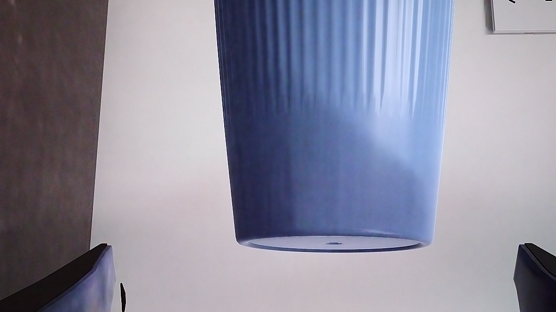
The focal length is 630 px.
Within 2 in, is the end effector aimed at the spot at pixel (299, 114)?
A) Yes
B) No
A) Yes
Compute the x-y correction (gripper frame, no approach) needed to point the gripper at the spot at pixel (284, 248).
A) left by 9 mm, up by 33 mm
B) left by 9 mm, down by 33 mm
B) left by 9 mm, down by 33 mm
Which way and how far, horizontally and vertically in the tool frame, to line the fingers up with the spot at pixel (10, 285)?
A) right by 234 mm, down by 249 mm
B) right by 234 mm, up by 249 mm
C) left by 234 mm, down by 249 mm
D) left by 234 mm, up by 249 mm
C) left by 234 mm, down by 249 mm
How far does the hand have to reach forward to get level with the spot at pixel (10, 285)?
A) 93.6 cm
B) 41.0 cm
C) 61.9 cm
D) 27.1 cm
D) 27.1 cm
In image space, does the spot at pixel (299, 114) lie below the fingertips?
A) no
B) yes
A) no
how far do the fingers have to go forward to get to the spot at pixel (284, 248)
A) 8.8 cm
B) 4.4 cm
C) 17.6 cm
B) 4.4 cm
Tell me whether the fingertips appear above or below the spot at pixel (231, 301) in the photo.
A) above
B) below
A) above
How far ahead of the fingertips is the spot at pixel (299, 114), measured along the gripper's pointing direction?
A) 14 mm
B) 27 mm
B) 27 mm
